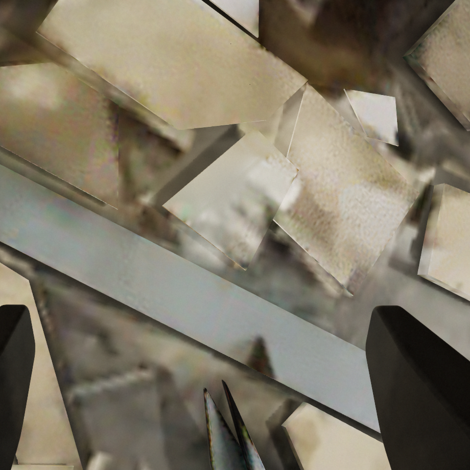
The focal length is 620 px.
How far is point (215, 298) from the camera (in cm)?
18.4
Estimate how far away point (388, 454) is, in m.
0.093
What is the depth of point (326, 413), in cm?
19.7
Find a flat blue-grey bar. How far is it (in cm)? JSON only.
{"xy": [92, 251], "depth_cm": 17.1}
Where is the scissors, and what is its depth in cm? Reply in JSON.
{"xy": [245, 455], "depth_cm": 17.8}
